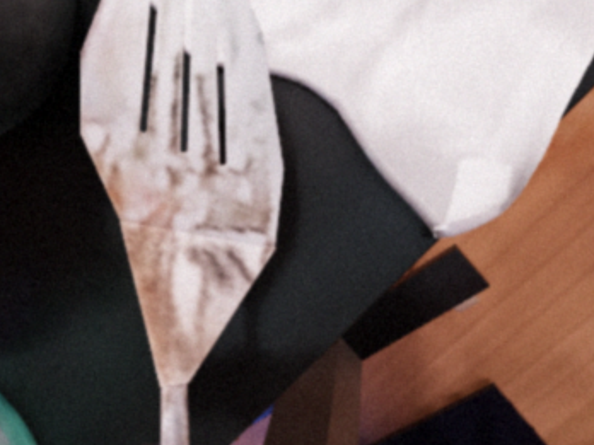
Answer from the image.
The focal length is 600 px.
Give me the difference in range between the spot at pixel (x=383, y=270) and the metal spatula at (x=205, y=220), the first being farther. Answer in inches. Answer in JSON. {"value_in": 6.9}
Distance of the metal spatula at (x=205, y=220) relative to the spot at pixel (x=43, y=94), in inches? Answer in JSON. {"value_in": 8.0}
Which is closer to where the photo was taken from, the spot at pixel (x=227, y=210) or the spot at pixel (x=34, y=367)? Answer in JSON. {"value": "spot at pixel (x=227, y=210)"}
Does the spot at pixel (x=43, y=94) or the spot at pixel (x=581, y=341) sit farther from the camera? Answer in JSON. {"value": "spot at pixel (x=581, y=341)"}
What depth does the camera see the spot at pixel (x=446, y=132) at, in inches? Answer in JSON. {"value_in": 12.6}
depth of the spot at pixel (x=369, y=404)
Answer in inches. Answer in JSON. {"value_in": 48.3}
If I drew a straight line from the spot at pixel (x=34, y=367) to the spot at pixel (x=446, y=132), how long would it be, in inches? Answer in JSON. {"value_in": 11.9}
What's the 3D distance the spot at pixel (x=581, y=341) to the spot at pixel (x=227, y=210), in inches? Answer in JSON. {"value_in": 43.2}
